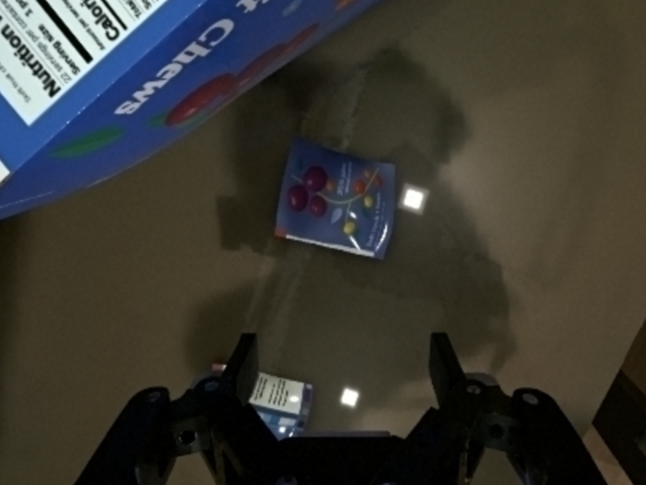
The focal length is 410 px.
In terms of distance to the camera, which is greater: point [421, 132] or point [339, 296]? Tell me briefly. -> Point [339, 296] is deeper.
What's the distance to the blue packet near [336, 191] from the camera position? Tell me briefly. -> Around 27.0 cm.
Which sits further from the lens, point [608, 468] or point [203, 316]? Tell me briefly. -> Point [608, 468] is more distant.
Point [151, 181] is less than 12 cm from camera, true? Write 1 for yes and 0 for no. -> 0
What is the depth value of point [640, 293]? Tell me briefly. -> Roughly 27.5 cm.
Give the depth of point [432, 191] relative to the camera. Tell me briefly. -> 27.4 cm from the camera.
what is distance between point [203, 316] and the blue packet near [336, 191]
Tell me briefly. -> Roughly 14.6 cm in a straight line.
